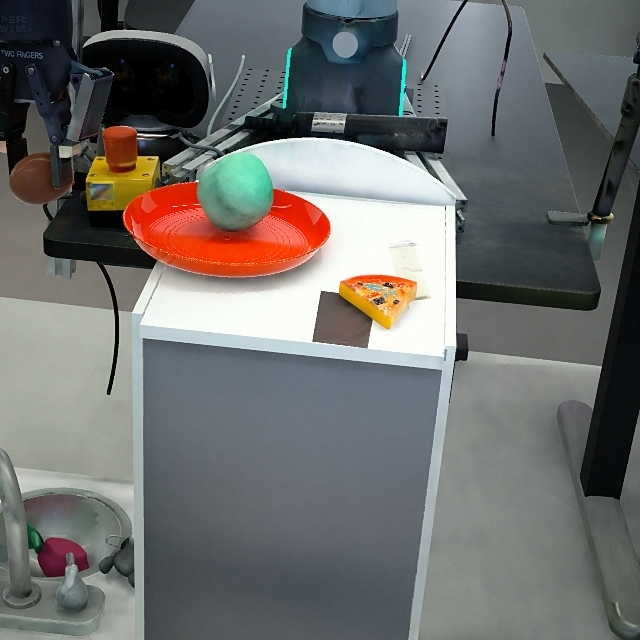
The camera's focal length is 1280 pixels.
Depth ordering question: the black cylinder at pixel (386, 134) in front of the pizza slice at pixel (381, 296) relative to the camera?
no

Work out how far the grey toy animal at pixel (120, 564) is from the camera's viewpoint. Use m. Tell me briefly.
I'd say 1.28 metres.

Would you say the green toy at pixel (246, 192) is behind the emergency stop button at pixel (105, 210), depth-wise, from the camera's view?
no

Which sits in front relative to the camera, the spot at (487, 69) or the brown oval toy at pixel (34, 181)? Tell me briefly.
The brown oval toy at pixel (34, 181), it seems.

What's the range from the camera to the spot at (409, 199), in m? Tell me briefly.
Close to 1.24 metres.

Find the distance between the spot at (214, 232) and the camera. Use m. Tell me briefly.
Depth: 1.13 metres.

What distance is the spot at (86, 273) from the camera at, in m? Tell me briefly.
Roughly 2.88 metres.

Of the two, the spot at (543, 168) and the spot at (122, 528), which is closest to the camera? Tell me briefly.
It looks like the spot at (122, 528) is nearer.

